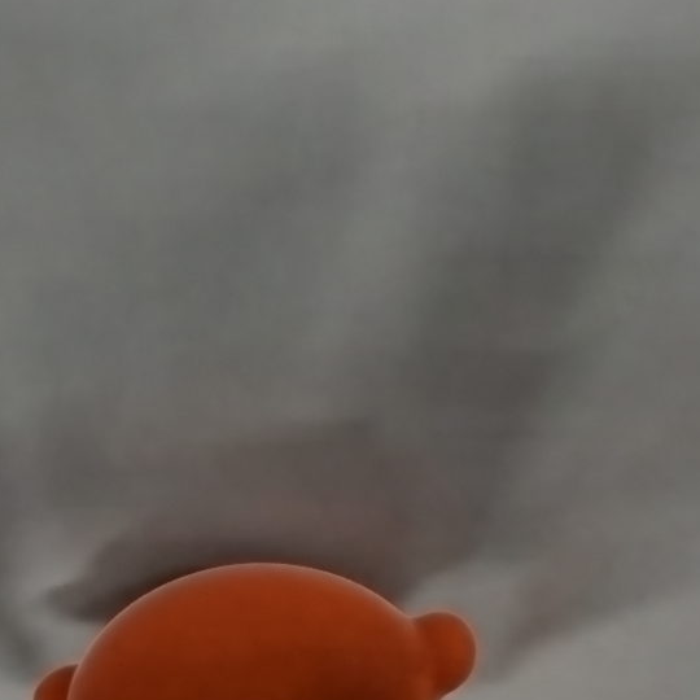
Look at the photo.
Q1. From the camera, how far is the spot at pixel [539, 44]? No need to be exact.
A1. 9cm.

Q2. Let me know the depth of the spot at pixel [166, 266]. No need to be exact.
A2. 10cm.

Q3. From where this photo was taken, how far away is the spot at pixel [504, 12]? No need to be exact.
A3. 8cm.

